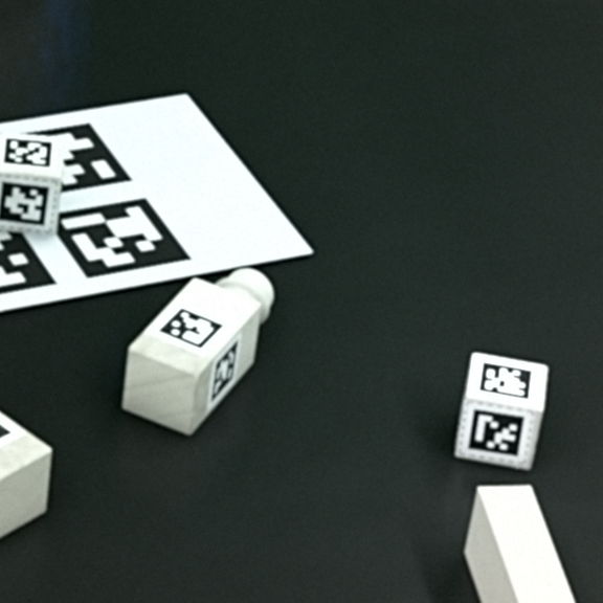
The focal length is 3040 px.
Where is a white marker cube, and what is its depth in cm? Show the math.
Pixel: (506, 421)
Edge pixels: (492, 462), (511, 360)
Apparent size = √((511 - 492)² + (462 - 360)²) = 104 px
True size ≈ 4.1 cm
Depth = focal length × true size / apparent size = 3040 × 4.1 / 104 = 119.8 cm
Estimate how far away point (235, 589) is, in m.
1.099
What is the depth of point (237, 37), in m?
1.414
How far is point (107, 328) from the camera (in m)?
1.219
